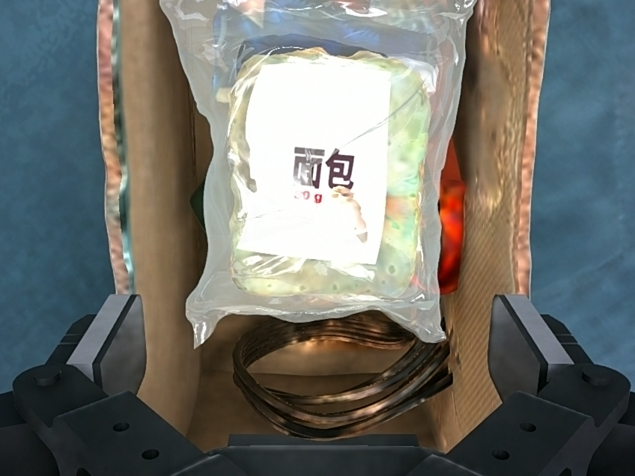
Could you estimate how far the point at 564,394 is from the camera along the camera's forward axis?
129 millimetres

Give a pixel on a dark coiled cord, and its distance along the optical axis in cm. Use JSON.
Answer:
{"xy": [366, 334], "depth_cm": 40.7}

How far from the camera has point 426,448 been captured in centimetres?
11.7

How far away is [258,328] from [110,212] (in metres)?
0.171

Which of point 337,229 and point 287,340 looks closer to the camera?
point 337,229

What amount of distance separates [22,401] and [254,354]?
268 mm

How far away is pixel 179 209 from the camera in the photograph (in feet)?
1.093

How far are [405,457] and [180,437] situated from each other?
0.114ft

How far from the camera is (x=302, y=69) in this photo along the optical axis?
24.3cm

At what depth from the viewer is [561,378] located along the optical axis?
0.135m

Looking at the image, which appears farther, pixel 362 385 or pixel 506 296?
pixel 362 385

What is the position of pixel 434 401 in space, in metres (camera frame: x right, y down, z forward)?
(0.058, 0.082, 0.365)

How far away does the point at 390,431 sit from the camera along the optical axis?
1.220ft

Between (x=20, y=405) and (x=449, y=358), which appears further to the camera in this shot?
(x=449, y=358)

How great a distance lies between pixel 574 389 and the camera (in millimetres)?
131

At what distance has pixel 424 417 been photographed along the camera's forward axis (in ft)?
1.257

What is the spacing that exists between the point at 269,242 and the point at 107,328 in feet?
0.347

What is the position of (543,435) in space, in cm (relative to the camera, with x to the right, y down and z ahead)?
(3.4, 2.9, 10.9)

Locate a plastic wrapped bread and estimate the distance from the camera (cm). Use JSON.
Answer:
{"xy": [302, 179], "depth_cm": 25.1}
